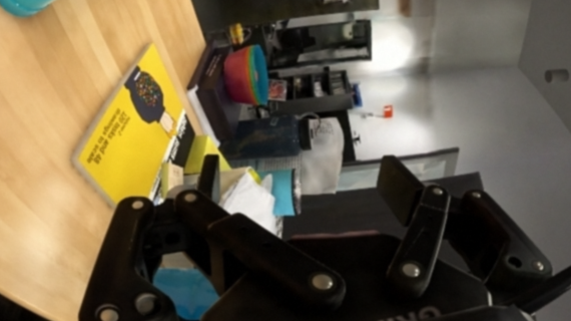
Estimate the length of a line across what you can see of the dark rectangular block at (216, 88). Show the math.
Real size ≈ 18.0 cm
Edges: (211, 55), (225, 139)
Size in the image = √((225 − 211)² + (139 − 55)²) = 85 px
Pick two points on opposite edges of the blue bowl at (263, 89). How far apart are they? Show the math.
Real size ≈ 12.5 cm
Edges: (256, 45), (263, 104)
Size in the image = √((263 − 256)² + (104 − 45)²) = 59 px
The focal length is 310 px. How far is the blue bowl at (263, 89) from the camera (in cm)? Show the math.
Depth = focal length × real size / size in the image = 310 × 12.5 / 59 = 65.7 cm
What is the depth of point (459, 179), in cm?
104.8
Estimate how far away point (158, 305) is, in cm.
6.2
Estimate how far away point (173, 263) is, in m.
0.389
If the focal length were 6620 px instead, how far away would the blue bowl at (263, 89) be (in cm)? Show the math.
Depth = focal length × real size / size in the image = 6620 × 12.5 / 59 = 1402.5 cm
